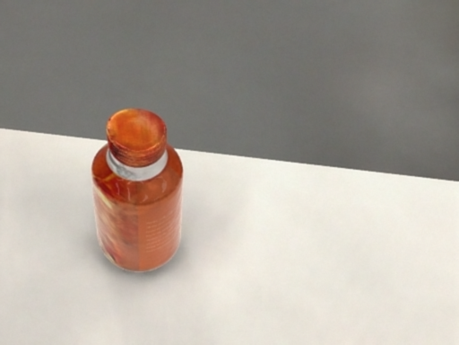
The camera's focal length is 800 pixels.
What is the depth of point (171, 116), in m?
1.798
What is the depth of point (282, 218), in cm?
65.1
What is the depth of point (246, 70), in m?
1.920
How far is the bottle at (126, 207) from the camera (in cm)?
57.0
